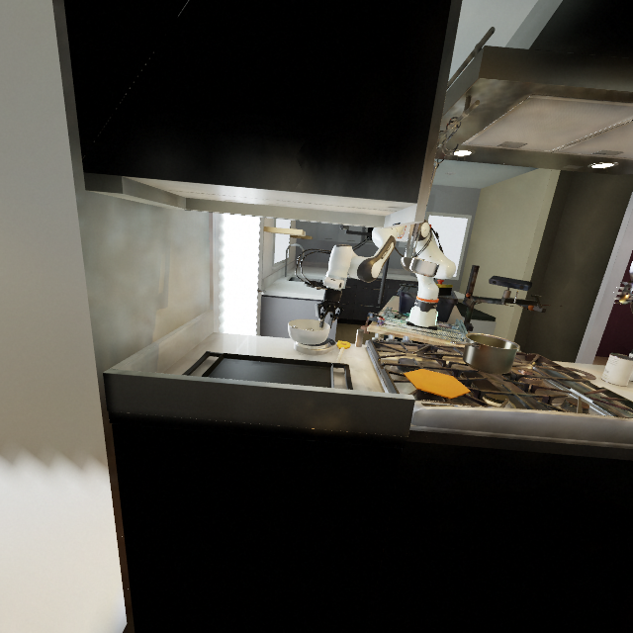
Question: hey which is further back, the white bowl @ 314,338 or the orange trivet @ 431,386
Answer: white bowl

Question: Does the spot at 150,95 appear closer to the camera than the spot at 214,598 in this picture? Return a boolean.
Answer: true

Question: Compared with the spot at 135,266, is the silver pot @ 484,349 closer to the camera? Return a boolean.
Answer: false

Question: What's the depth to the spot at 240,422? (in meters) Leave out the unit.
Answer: 0.699

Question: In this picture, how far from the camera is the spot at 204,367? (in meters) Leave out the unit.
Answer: 0.964

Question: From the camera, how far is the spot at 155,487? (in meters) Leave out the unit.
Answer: 0.753

